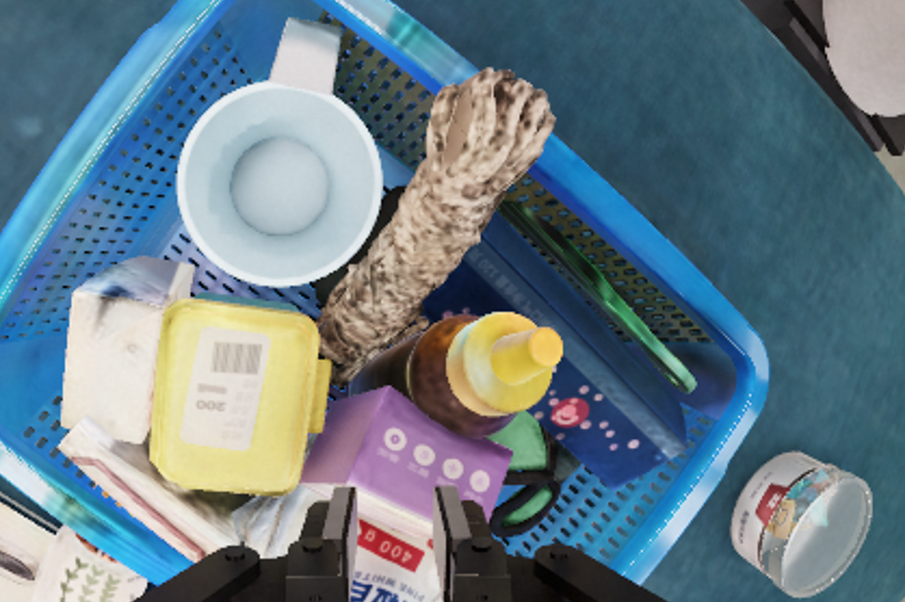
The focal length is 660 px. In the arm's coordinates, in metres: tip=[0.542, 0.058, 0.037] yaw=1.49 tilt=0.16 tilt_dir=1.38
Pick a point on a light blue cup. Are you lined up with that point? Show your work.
Light blue cup: pixel (280, 148)
Where the gripper would land: (368, 449)
Offset right in the picture ≈ -0.032 m
Offset up in the picture ≈ 0.123 m
Picture right, in the arm's axes = (cos(yaw), sin(yaw)) = (cos(1.49), sin(1.49)) = (0.081, 0.997)
Picture up, in the arm's axes = (-sin(yaw), cos(yaw)) = (-0.997, 0.081)
Move = offset right · picture right + offset up · picture up = -0.032 · (0.081, 0.997) + 0.123 · (-0.997, 0.081) = (-0.125, -0.022) m
Goal = tip + move = (0.542, 0.058) + (-0.125, -0.022) = (0.417, 0.036) m
Distance to move = √((-0.125)² + (-0.022)²) = 0.127 m
Lined up (within 0.02 m)? 0.127 ≥ 0.02, so no
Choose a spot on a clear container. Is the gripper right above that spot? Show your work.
Clear container: pixel (769, 490)
Where the gripper would land: (368, 449)
Offset right in the picture ≈ 0.308 m
Offset up in the picture ≈ -0.113 m
Picture right, in the arm's axes = (cos(yaw), sin(yaw)) = (cos(1.49), sin(1.49)) = (0.081, 0.997)
Picture up, in the arm's axes = (-sin(yaw), cos(yaw)) = (-0.997, 0.081)
Move = offset right · picture right + offset up · picture up = 0.308 · (0.081, 0.997) + (-0.113) · (-0.997, 0.081) = (0.138, 0.298) m
Goal = tip + move = (0.542, 0.058) + (0.138, 0.298) = (0.680, 0.356) m
Distance to move = √(0.138² + 0.298²) = 0.328 m
Lined up (within 0.02 m)? 0.328 ≥ 0.02, so no
